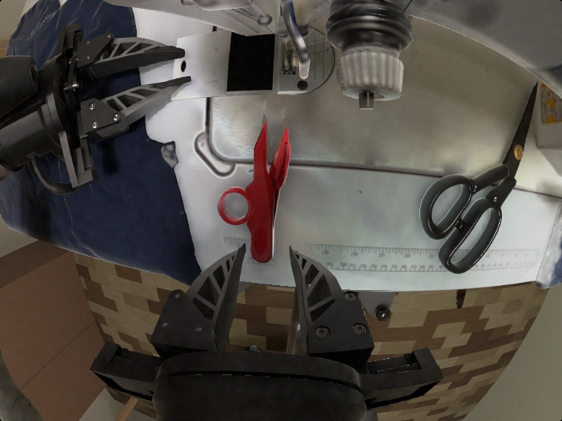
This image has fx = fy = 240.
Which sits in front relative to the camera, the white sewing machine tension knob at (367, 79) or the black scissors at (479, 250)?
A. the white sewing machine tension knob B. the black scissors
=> A
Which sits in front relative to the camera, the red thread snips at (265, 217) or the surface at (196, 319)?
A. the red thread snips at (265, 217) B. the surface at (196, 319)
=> B
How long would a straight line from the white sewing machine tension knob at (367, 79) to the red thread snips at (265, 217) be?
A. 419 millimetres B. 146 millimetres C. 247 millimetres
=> B
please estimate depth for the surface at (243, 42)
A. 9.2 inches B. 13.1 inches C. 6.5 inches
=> C
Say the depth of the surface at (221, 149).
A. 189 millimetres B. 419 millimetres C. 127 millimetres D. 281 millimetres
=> A
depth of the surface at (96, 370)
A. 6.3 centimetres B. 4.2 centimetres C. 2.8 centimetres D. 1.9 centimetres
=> A
